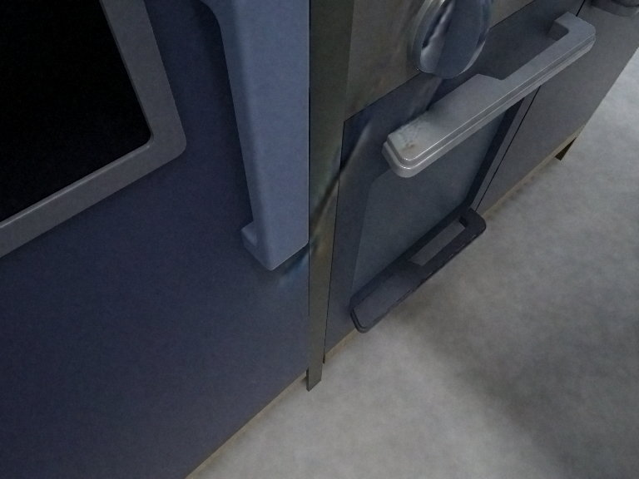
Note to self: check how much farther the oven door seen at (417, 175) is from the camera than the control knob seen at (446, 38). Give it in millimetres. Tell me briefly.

Looks like 178mm.

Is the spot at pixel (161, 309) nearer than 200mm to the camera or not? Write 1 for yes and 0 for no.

0

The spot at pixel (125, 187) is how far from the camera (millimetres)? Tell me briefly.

Maybe 176mm.

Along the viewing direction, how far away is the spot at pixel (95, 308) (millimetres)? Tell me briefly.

About 211mm.

